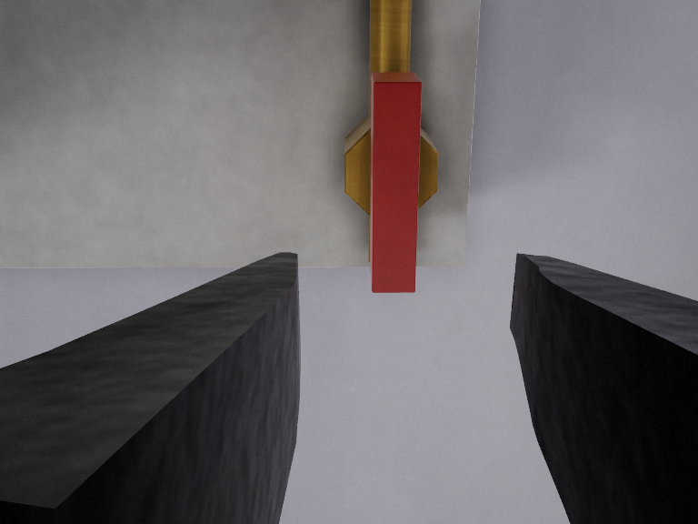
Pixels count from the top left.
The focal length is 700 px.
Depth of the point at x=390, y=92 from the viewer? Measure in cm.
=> 11.6 centimetres
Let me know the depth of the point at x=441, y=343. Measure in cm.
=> 21.9 centimetres
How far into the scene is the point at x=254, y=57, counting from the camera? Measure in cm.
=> 14.3 centimetres
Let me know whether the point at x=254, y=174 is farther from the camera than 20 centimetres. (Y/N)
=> N
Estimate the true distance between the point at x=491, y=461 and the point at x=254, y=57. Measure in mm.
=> 158 millimetres
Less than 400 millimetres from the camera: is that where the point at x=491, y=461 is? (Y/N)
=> Y
